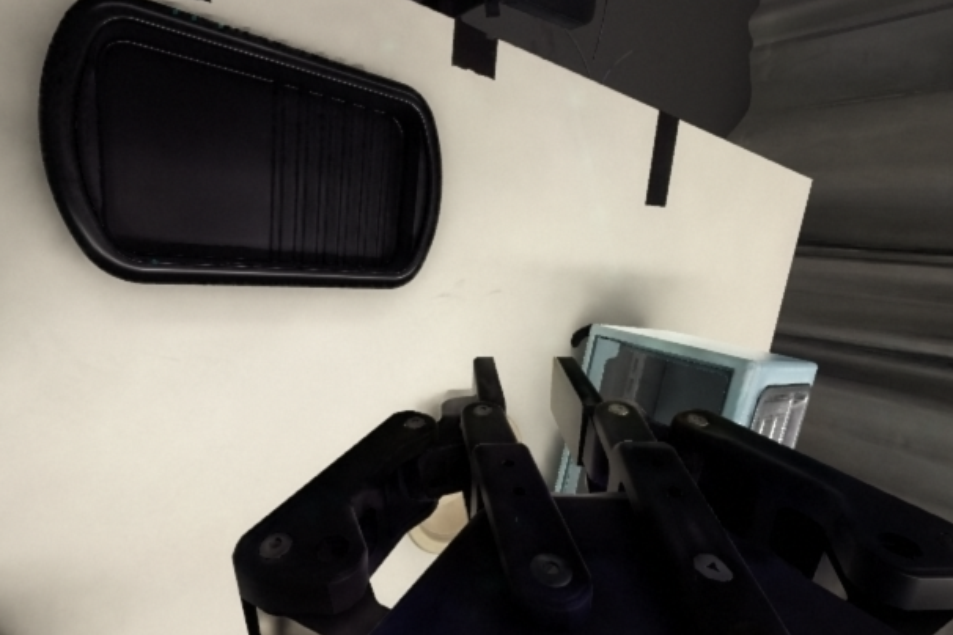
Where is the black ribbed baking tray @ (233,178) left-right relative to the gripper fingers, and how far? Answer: Maybe 17.0 cm left.
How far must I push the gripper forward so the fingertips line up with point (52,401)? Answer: That'd be 10.3 cm.
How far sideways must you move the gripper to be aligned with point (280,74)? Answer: Just about 13.5 cm left.
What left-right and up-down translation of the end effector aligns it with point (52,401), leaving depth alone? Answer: 26.9 cm left and 6.6 cm down, then it's aligned.
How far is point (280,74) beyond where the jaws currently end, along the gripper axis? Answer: About 20.1 cm, forward only.
